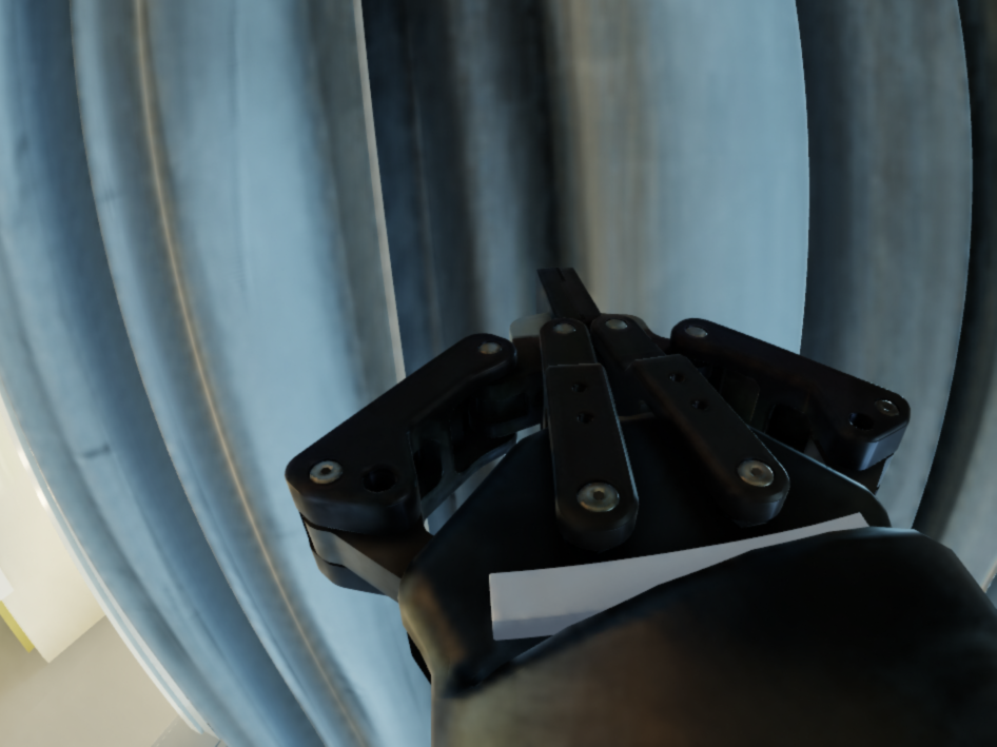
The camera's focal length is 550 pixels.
<question>Point (534, 138): how far in front of the fingers, along the direction the hand points?
A) 64mm
B) 128mm</question>
<answer>B</answer>
<question>Does the hand's line of travel pass point (433, 281) at a distance of 31mm or less?
A) No
B) Yes</question>
<answer>A</answer>
<question>Please find the distance between point (249, 23) and the gripper's fingertips.
A) 101mm
B) 200mm</question>
<answer>B</answer>
<question>How far should the end effector advance along its axis to be level with point (433, 281)?
A) 587mm
B) 151mm
C) 298mm</question>
<answer>B</answer>
<question>What's the vertical misalignment between the gripper heading and point (534, 138), seen in the wrist cam?
A) down 34mm
B) up 34mm</question>
<answer>B</answer>
